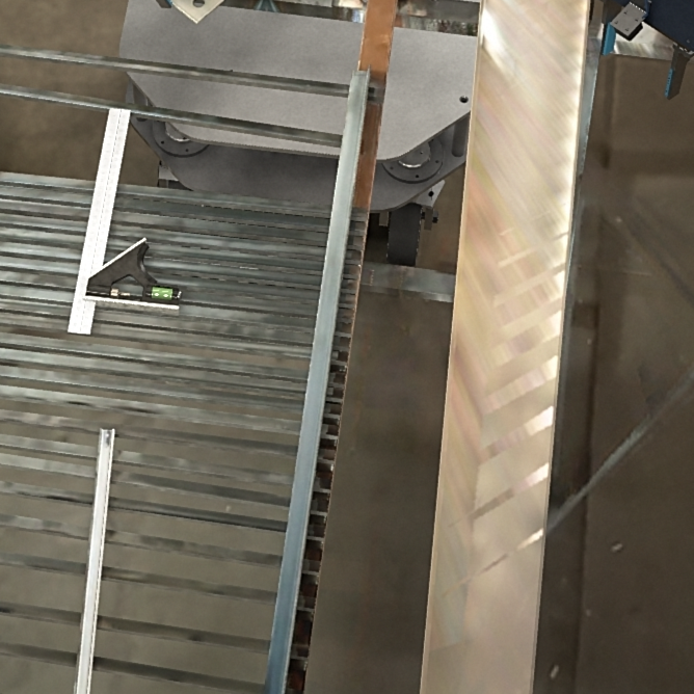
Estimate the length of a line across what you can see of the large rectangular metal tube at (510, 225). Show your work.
Physical span ≈ 9.9 cm
Endpoints: (461, 221), (571, 231)
Span in the image = √((571 - 461)² + (231 - 221)²) = 110 px
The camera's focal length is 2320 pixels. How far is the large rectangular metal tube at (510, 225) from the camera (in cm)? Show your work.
Distance = focal length · physical span / span in the image = 2320 · 9.9 / 110 = 208.8 cm
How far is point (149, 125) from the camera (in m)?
3.48
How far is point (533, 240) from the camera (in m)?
2.11
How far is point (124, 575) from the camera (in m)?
2.47
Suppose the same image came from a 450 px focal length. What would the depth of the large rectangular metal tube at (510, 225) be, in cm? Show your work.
Distance = focal length · physical span / span in the image = 450 · 9.9 / 110 = 40.5 cm
